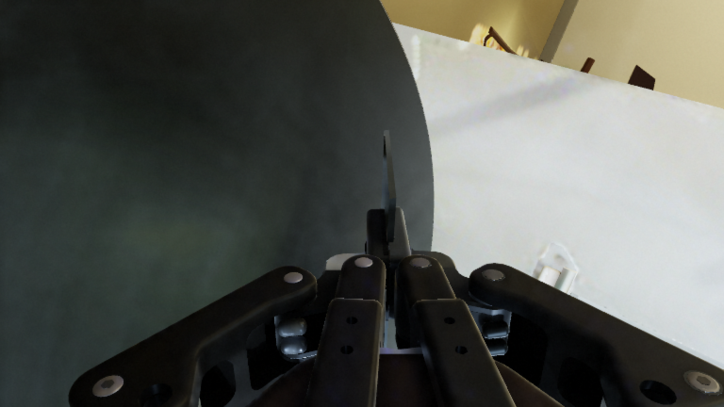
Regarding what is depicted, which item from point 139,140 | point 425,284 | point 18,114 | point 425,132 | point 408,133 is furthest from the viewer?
point 425,132

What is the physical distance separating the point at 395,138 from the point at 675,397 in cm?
28.9

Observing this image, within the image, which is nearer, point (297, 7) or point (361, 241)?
point (297, 7)

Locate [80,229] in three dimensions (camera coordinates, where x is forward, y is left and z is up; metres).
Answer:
(0.174, 0.102, -0.009)

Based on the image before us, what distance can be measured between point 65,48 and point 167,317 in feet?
0.44

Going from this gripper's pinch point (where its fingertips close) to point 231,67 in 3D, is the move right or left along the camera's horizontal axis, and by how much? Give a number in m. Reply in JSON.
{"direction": "left", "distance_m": 0.063}

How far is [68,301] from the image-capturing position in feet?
0.60

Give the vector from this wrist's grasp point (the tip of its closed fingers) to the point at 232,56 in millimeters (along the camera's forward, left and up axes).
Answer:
(26, 62, 72)

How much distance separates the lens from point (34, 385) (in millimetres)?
184

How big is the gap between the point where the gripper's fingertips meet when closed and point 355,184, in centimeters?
16.5

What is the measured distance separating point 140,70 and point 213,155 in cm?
5.3

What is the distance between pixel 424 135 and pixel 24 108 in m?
0.30

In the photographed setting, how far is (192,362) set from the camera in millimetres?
96

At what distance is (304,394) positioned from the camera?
0.09 m

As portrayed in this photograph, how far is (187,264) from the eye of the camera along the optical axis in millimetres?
228

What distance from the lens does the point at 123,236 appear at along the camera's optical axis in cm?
19.1

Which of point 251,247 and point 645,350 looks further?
point 251,247

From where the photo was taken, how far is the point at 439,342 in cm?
9.4

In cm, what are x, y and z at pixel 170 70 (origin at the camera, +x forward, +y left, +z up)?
(17.9, 7.1, 5.0)

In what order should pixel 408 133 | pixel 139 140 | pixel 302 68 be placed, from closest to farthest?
pixel 139 140 < pixel 302 68 < pixel 408 133

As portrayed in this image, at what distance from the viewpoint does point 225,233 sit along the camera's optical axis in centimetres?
24.2

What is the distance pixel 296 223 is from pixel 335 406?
0.22 metres

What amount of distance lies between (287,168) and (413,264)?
5.94 inches

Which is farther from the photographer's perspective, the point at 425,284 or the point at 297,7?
the point at 297,7

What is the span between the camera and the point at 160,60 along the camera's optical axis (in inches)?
6.86

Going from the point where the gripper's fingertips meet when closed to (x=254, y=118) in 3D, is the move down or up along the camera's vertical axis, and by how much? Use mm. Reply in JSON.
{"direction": "up", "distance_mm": 51}

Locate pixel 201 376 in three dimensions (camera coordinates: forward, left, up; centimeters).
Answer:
(10.1, 3.4, -3.6)
